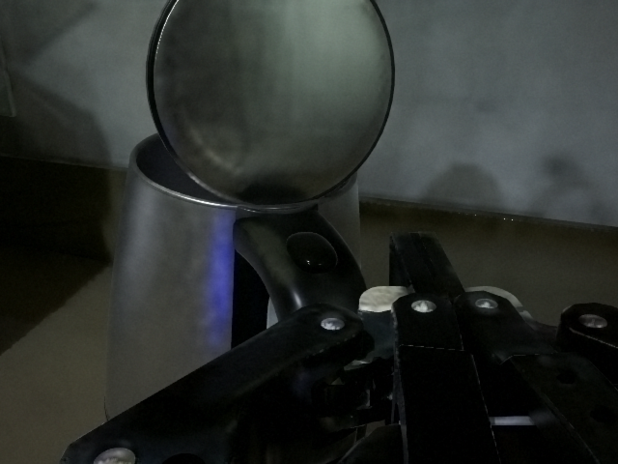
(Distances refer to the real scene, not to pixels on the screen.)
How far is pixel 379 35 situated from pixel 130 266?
142 millimetres

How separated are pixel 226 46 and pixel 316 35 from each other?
3.5 centimetres

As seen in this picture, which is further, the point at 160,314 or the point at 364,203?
the point at 364,203

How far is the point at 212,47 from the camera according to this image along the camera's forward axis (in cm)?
22.3

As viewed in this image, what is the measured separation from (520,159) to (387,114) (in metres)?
0.250

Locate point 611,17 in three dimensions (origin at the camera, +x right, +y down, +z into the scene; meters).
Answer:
(0.199, -0.141, 0.420)

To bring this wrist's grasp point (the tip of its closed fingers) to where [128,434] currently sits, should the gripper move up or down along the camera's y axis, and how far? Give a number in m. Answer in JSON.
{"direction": "down", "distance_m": 0.020}

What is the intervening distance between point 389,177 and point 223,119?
0.306 meters

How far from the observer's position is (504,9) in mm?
443

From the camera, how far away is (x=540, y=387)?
9.3 cm

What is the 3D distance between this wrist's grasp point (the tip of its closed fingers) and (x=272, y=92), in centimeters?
9.8

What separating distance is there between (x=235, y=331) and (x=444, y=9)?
31.0 centimetres

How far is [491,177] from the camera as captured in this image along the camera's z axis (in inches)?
19.22

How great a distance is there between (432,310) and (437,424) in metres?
0.038

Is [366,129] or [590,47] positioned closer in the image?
[366,129]

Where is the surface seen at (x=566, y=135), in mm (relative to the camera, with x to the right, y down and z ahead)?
(184, -69, 456)

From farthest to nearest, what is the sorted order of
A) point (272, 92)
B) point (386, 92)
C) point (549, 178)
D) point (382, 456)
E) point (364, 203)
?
point (364, 203)
point (549, 178)
point (386, 92)
point (272, 92)
point (382, 456)

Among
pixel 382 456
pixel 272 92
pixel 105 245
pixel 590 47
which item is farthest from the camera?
pixel 105 245

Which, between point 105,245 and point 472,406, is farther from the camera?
point 105,245

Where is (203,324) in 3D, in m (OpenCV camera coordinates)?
(-0.044, 0.039, 0.263)

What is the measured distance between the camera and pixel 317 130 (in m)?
0.247

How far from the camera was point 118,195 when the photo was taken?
2.083 ft

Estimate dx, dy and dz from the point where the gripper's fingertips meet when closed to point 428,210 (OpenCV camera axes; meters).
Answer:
(0.069, -0.026, 0.338)

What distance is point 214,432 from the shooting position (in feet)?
0.287

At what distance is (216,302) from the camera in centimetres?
25.9

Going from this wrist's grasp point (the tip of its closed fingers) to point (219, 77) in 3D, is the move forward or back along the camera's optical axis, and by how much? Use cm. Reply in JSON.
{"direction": "forward", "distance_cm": 5.7}

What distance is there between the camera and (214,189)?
24.2 centimetres
